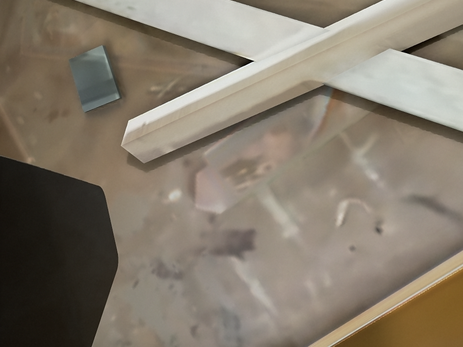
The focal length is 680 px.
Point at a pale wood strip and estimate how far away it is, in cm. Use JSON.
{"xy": [428, 15], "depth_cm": 25.2}
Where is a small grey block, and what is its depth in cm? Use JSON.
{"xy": [97, 95], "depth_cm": 32.7}
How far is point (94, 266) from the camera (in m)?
0.073
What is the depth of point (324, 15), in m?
0.280
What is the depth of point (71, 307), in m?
0.066
